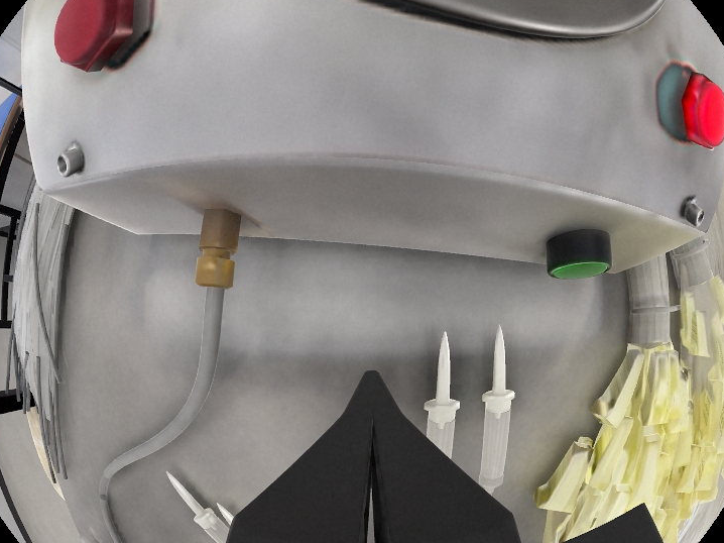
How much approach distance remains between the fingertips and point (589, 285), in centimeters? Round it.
3

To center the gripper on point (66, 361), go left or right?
left

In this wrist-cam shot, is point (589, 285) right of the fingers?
yes

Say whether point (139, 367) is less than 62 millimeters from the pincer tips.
no

